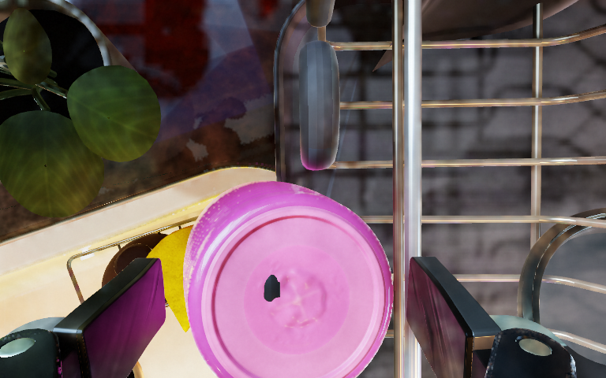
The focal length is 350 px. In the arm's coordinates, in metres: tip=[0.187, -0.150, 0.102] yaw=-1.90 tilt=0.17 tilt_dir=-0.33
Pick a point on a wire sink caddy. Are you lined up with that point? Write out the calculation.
Wire sink caddy: pixel (69, 269)
Where the gripper would land: (292, 248)
Gap right in the image ≈ -0.202 m
Gap up in the image ≈ -0.053 m
Image right, in the arm's axes = (cos(yaw), sin(yaw)) = (cos(-1.90), sin(-1.90)) = (-0.323, -0.946)
Image up, in the arm's axes = (-sin(yaw), cos(yaw)) = (0.946, -0.323)
Move = gap right * image right + gap up * image up = -0.202 * (-0.323, -0.946) + (-0.053) * (0.946, -0.323) = (0.015, 0.208) m
Target = tip + move = (0.187, -0.150) + (0.015, 0.208) = (0.202, 0.058) m
Length of the move = sqrt(0.015^2 + 0.208^2) = 0.209 m
Lined up (within 0.02 m)? 0.209 >= 0.02, so no
